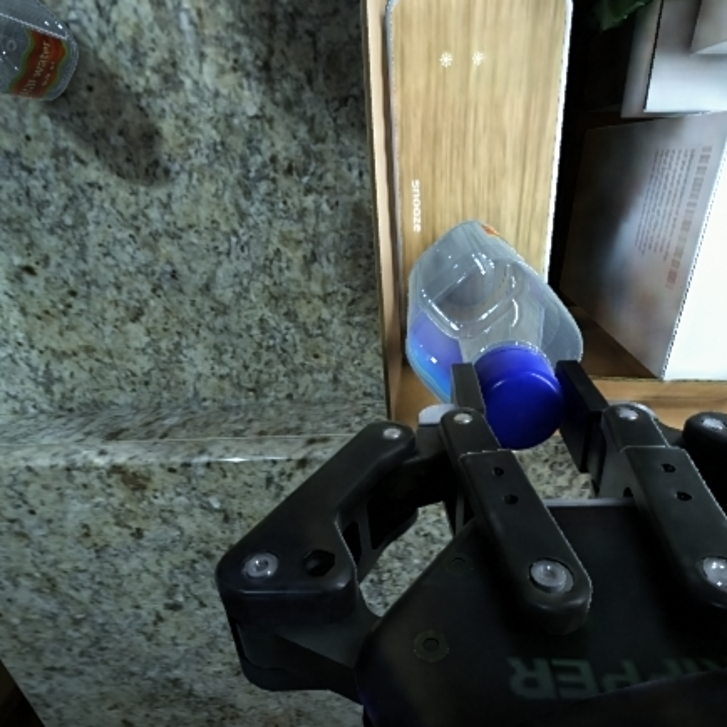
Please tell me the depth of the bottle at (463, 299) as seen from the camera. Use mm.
184 mm

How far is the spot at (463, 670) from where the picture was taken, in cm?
6.2 cm

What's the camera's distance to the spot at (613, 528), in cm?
8.4 cm

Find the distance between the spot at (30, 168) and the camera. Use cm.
49.1 cm

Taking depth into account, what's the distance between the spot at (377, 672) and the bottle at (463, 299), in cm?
14.2 cm

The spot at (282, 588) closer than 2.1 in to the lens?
no

